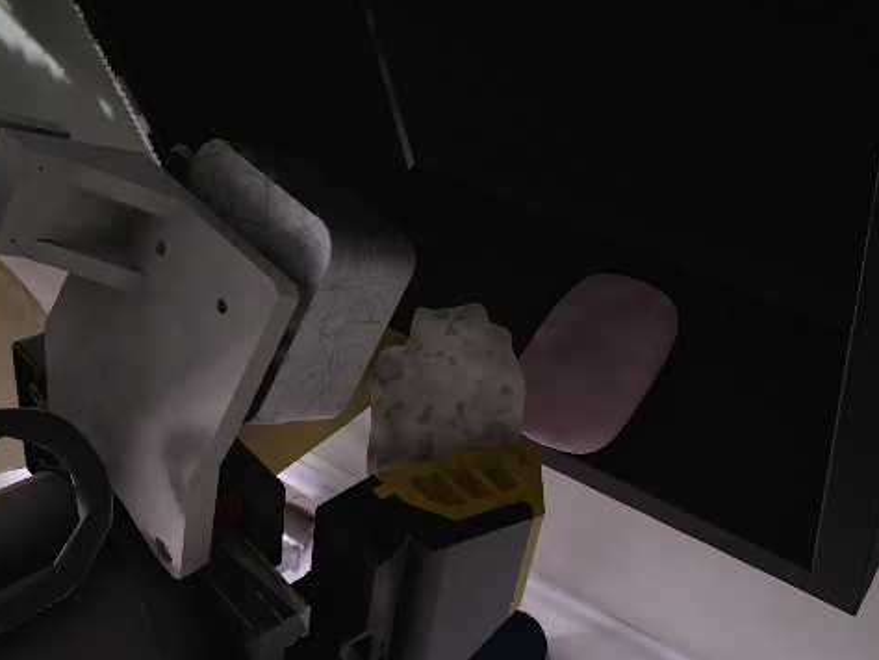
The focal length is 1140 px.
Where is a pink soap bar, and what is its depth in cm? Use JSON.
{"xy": [618, 356], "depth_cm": 37.9}
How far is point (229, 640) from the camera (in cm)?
23.3
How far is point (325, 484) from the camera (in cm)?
81.8
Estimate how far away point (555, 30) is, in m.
0.361
